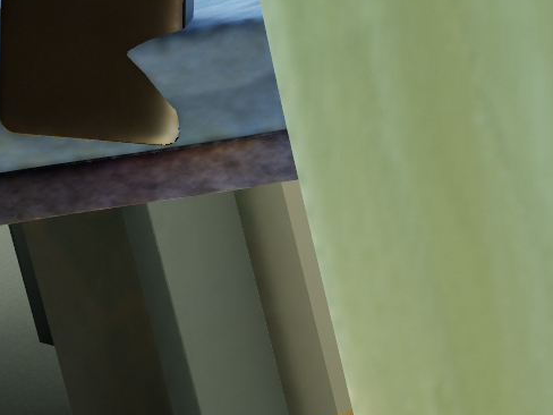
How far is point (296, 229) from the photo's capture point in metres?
2.184

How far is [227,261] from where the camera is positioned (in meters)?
2.228

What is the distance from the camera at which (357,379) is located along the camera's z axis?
0.157 meters

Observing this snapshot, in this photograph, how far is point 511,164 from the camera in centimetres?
13.7

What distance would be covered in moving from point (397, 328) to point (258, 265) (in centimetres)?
212.9

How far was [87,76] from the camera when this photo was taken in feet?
1.066

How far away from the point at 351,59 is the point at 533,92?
13 mm

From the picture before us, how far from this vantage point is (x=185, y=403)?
7.357 feet

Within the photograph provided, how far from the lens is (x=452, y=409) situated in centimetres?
14.6

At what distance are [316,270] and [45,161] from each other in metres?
1.860

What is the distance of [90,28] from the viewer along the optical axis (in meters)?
0.323

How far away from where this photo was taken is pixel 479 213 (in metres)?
0.139

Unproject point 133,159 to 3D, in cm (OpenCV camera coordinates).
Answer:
(-1.7, -0.6, 32.8)

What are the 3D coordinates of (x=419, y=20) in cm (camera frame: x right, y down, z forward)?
(0.7, -0.9, 13.8)

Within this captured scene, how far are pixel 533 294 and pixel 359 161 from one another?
1.3 centimetres

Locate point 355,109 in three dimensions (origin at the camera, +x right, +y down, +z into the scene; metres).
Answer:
(0.004, -0.005, 0.145)
